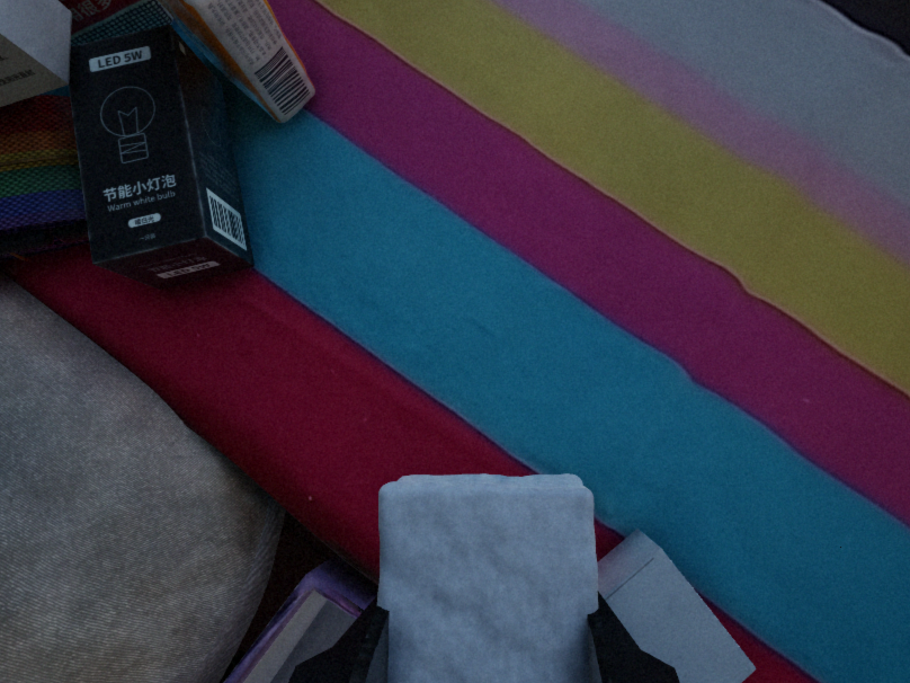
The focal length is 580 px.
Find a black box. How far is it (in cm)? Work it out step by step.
Pixel: (136, 132)
Endpoints: (131, 32), (177, 286)
Apparent span = sqrt((177 - 131)**2 + (286 - 32)**2) = 258 px
Physical span ~ 9.2 cm
Distance from the camera = focal length * physical span / apparent span = 580 * 9.2 / 258 = 20.7 cm
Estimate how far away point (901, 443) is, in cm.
22.2
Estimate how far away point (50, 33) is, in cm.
19.9
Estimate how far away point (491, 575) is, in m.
0.122
